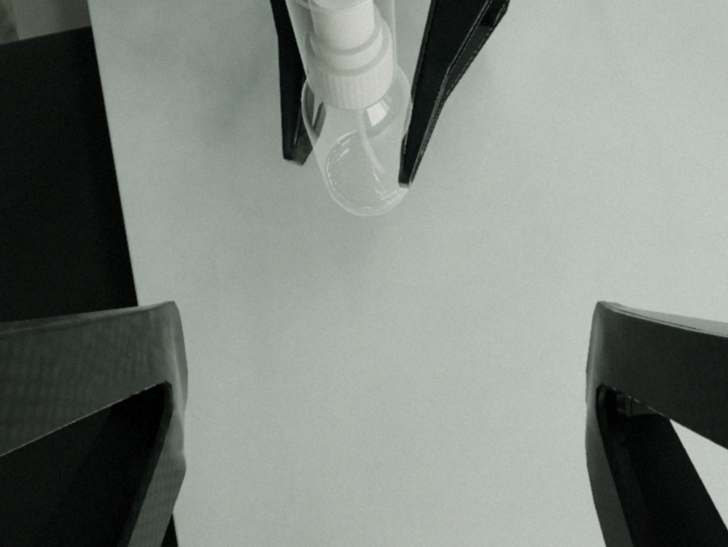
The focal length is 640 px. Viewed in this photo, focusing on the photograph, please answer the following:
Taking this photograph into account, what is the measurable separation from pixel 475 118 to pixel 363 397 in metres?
0.124

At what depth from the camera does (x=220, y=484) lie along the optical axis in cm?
24.3

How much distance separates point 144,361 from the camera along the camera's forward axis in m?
0.073

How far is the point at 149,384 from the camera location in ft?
0.242

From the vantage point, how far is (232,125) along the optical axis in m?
0.274

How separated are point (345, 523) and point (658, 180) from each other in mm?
182

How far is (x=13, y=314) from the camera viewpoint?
53.1 cm

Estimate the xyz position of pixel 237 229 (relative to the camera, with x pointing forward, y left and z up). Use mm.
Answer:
(264, 51, 18)

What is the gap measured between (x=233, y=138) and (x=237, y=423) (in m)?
0.117

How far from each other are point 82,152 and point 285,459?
0.417 meters

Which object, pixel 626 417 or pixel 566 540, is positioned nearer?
pixel 626 417

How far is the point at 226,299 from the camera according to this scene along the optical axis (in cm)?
25.8

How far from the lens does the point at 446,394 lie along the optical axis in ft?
0.802

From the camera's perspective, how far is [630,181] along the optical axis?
0.258 metres

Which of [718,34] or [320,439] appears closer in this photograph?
[320,439]

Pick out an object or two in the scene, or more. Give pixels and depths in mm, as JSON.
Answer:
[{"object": "clear bottle cover", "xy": [333, 49], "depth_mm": 138}]

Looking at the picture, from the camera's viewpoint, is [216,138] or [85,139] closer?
[216,138]

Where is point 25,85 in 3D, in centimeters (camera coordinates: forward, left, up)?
(57.6, 29.8, 16.6)
